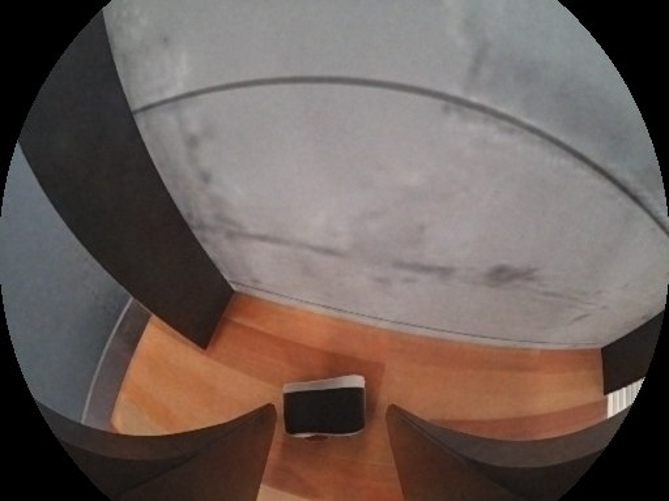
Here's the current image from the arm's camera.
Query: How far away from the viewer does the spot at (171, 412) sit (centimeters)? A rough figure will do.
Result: Approx. 9 cm.
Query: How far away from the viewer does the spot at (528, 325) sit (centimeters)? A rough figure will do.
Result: Approx. 8 cm.
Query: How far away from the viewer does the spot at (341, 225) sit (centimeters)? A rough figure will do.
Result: Approx. 7 cm.
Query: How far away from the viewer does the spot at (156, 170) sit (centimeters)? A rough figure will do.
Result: Approx. 6 cm.
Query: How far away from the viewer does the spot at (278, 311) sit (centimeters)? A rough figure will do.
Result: Approx. 13 cm.
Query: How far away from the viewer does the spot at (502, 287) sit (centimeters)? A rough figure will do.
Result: Approx. 7 cm.
